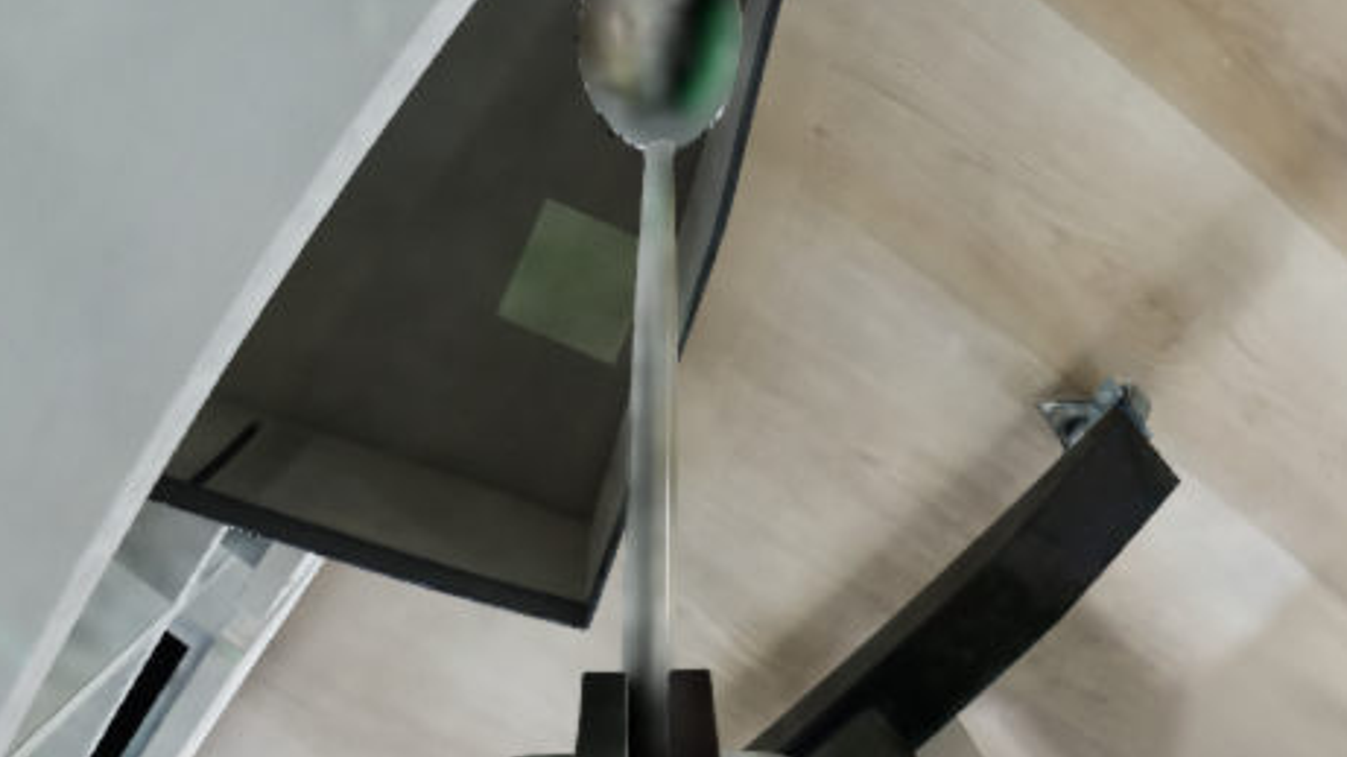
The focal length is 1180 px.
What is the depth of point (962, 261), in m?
0.849
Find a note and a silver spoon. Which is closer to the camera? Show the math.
Note: at (568, 276), depth ≈ 45.2 cm
Silver spoon: at (650, 48), depth ≈ 23.2 cm
Comparison: 23.2 < 45.2
Answer: silver spoon
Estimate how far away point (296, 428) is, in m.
0.452
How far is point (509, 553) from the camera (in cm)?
40.6
